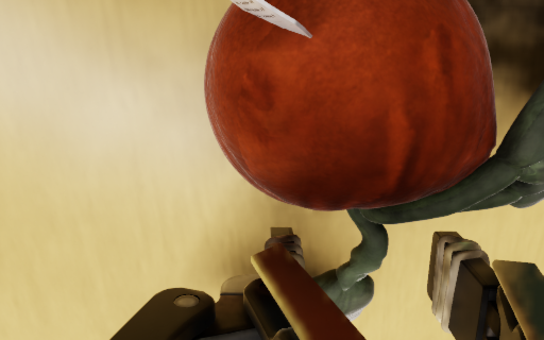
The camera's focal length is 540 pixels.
the surface at (36,254) depth estimate (centimeters): 23
measured depth of the surface at (516,239) (centimeters): 23
Euclidean distance the surface at (36,254) to the surface at (516,239) (centimeters): 20
closer one (the surface at (158,150), the surface at (409,71)): surface at (409,71)
the surface at (381,12) camera range (centimeters): 11
depth order the surface at (362,115) vs the surface at (71,166) - farther: surface at (71,166)
3D dist the surface at (409,71) to the surface at (158,150) (centimeters): 12
range the surface at (362,115) to the surface at (381,12) (centimeters): 2
